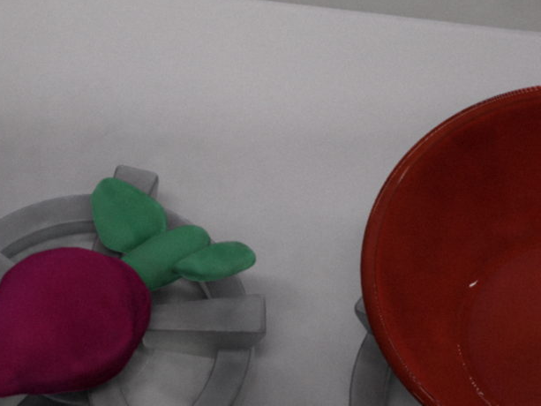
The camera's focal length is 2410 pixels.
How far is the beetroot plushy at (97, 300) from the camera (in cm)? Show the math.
Actual size ≈ 4.9 cm
Edges: (55, 248), (136, 348)
Size in pixels = √((136 − 55)² + (348 − 248)²) = 129 px
Depth = focal length × actual size / size in pixels = 2410 × 4.9 / 129 = 91.5 cm
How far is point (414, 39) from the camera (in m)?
1.013
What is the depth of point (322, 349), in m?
0.939
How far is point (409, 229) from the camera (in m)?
0.895
